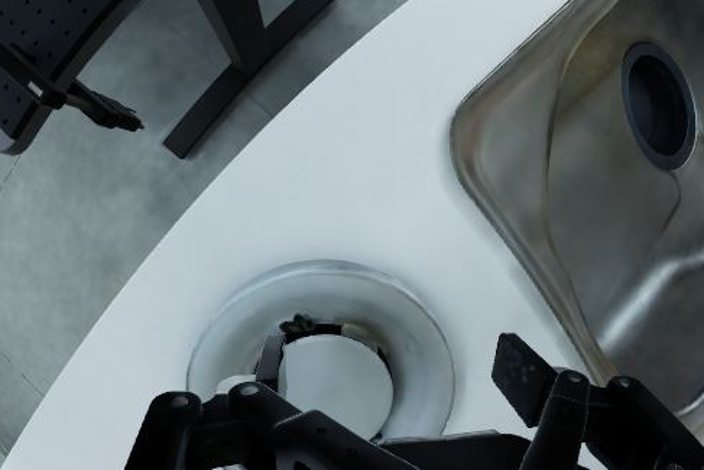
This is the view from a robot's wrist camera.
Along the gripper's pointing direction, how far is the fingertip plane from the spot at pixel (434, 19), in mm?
Approximately 55mm
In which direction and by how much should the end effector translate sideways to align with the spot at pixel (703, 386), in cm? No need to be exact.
Right: 37cm
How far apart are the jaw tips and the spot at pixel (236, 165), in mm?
Approximately 110mm
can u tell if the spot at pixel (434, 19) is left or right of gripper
Right
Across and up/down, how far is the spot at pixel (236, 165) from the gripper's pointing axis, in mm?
Left: 69mm, up: 72mm
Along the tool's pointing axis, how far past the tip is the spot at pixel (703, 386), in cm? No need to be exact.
Approximately 7cm
